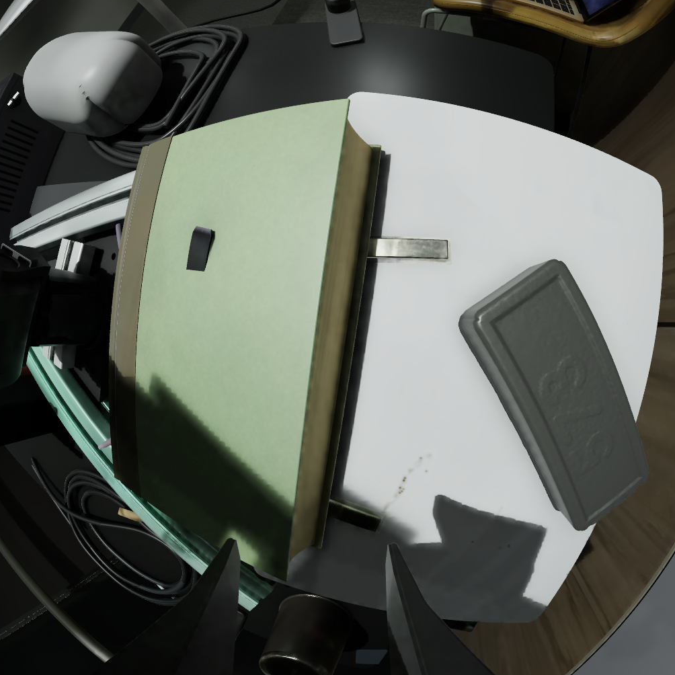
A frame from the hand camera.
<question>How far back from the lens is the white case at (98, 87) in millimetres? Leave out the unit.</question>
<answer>179</answer>
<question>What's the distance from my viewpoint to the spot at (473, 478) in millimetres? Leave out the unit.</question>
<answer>153</answer>
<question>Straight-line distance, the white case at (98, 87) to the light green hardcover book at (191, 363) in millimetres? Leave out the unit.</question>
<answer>262</answer>
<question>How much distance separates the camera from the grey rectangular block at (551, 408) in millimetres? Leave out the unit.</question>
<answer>119</answer>
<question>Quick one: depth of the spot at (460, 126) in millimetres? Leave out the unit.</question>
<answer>146</answer>
